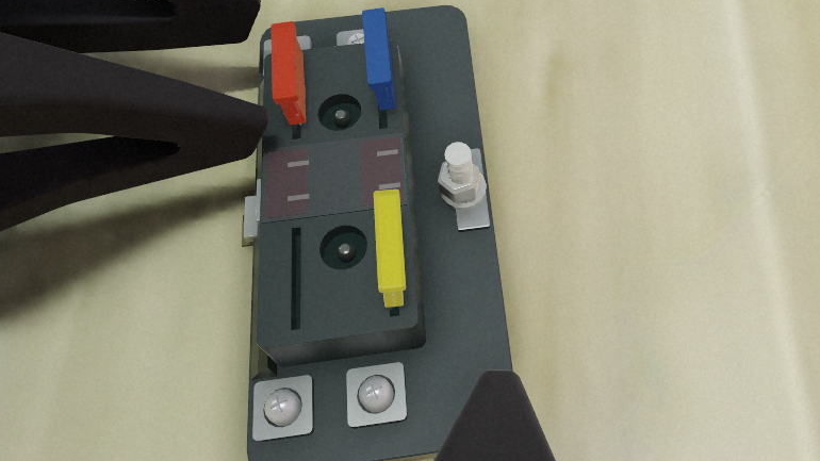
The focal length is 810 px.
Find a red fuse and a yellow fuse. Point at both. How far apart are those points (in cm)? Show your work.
Red fuse: at (293, 92), depth ≈ 14.9 cm
Yellow fuse: at (389, 215), depth ≈ 13.7 cm
Offset across the image ≈ 2.9 cm
Depth offset = 14.9 − 13.7 = 1.2 cm
Distance = √(offset across the image² + depth offset²) = √(2.9² + 1.2²) = 3.1 cm
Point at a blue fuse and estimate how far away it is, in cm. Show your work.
Position in the image: (377, 51)
Edges: (373, 8), (383, 109)
Apparent size = √((383 − 373)² + (109 − 8)²) = 101 px
Physical size ≈ 2.0 cm
Depth = focal length × physical size ÷ apparent size = 810 × 2.0 ÷ 101 = 16.0 cm
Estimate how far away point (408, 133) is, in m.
0.169
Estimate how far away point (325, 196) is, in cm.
15.2
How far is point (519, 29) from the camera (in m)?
0.196
